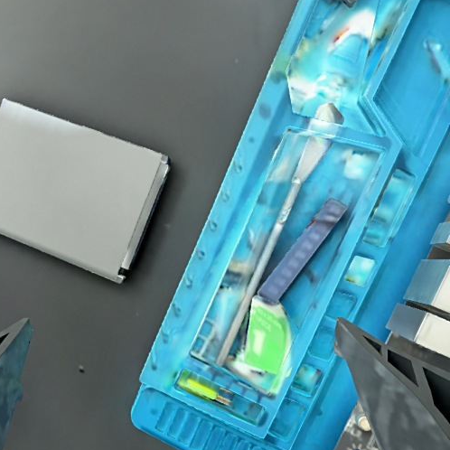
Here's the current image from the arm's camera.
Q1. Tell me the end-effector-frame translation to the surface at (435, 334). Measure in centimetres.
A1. right 9.6 centimetres, down 2.5 centimetres and forward 3.8 centimetres

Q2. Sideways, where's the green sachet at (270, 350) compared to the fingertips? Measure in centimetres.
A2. right 4.7 centimetres

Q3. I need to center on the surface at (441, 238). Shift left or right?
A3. right

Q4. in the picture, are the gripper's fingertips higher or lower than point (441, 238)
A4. lower

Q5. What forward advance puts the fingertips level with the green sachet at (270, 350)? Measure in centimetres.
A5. about 8.0 centimetres

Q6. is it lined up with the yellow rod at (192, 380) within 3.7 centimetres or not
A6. no

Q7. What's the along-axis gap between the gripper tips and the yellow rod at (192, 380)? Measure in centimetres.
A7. about 7.8 centimetres

